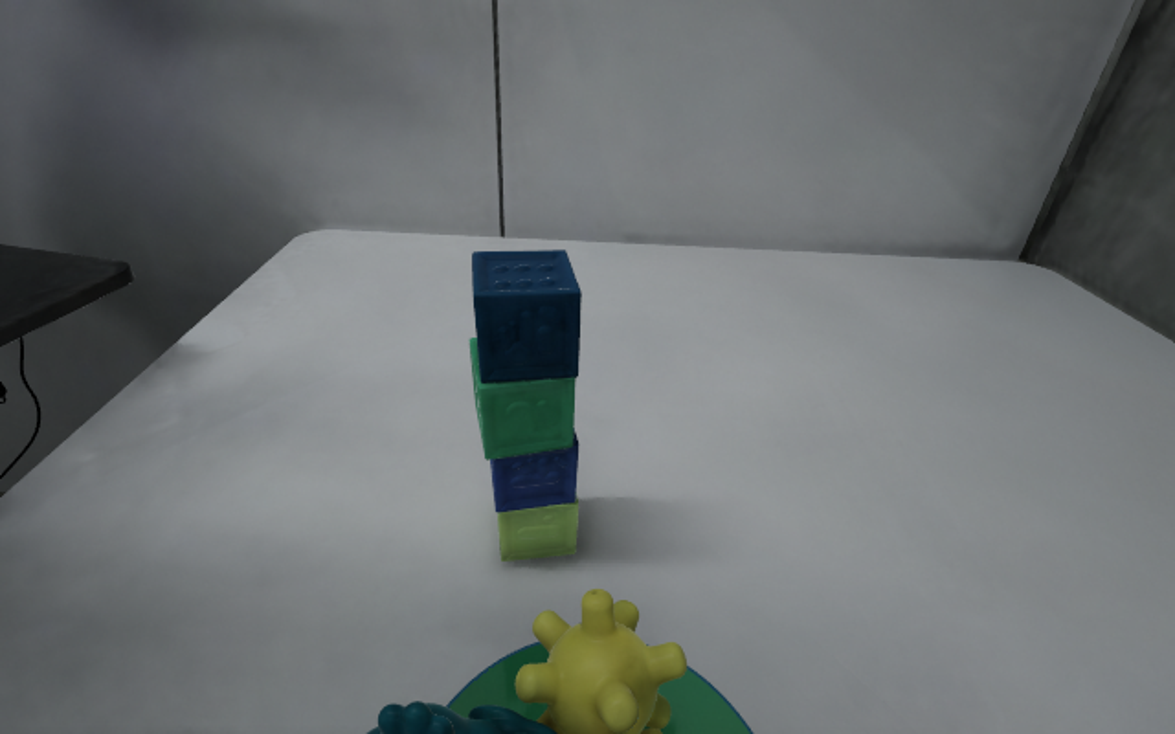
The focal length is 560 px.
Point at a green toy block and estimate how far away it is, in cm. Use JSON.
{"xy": [522, 410], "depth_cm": 31.3}
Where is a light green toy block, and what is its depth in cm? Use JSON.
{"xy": [559, 520], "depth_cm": 38.2}
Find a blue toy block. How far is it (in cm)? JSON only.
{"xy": [527, 485], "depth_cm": 35.5}
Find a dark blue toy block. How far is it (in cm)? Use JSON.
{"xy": [537, 323], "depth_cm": 28.7}
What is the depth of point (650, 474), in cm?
47.8
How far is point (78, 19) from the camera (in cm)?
73.3
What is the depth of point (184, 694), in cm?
31.3
